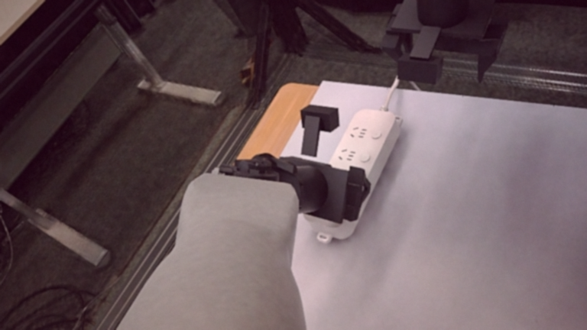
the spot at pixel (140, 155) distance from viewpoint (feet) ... 6.4
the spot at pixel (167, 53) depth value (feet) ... 7.7
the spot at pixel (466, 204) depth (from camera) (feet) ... 2.1
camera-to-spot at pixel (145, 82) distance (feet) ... 7.3
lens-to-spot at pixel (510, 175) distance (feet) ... 2.1
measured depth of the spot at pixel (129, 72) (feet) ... 7.8
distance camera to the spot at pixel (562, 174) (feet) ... 2.0
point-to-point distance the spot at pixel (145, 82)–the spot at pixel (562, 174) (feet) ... 6.4
